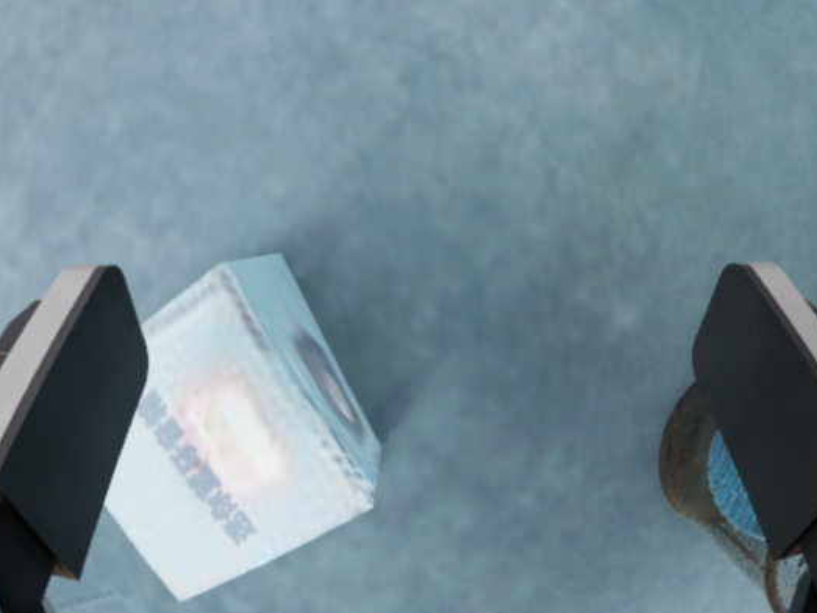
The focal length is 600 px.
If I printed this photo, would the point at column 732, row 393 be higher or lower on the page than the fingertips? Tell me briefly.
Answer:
The point at column 732, row 393 is lower in the photo.
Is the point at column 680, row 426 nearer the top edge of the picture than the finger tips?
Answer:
No.
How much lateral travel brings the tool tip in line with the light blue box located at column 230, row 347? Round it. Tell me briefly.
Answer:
About 5 centimeters left, I think.
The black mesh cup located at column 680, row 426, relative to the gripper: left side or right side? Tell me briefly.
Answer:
Going by the photo, right.
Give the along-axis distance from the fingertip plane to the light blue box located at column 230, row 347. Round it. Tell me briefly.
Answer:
About 4 centimeters along the axis.
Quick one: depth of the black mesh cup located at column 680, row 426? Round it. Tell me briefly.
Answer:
Close to 23 centimeters.
